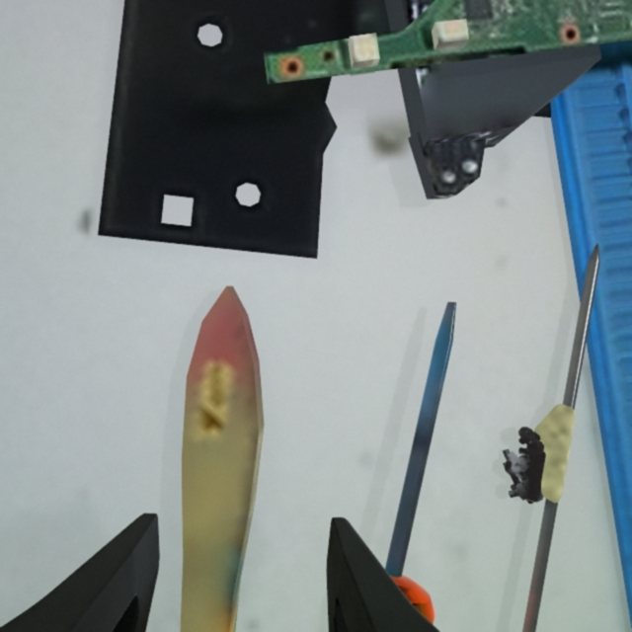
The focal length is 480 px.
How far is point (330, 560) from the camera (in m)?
0.10
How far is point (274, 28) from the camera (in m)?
0.13
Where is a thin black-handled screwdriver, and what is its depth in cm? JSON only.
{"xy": [544, 459], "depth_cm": 12.7}
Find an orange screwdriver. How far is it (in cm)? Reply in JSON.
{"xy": [445, 342], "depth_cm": 12.1}
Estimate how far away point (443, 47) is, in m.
0.11
